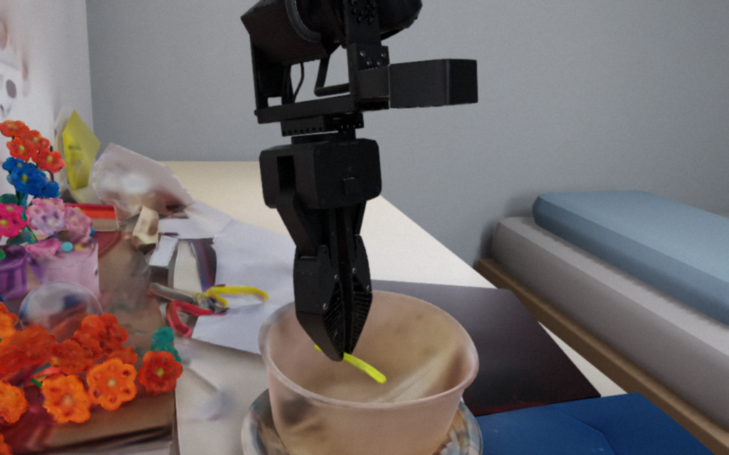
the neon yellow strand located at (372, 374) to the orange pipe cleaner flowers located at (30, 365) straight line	33 cm.
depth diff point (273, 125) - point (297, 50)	169 cm.
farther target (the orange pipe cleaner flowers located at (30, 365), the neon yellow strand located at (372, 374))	The orange pipe cleaner flowers.
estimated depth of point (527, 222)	235 cm.
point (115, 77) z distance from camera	196 cm.
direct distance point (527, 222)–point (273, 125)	102 cm.
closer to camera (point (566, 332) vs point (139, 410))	Point (139, 410).
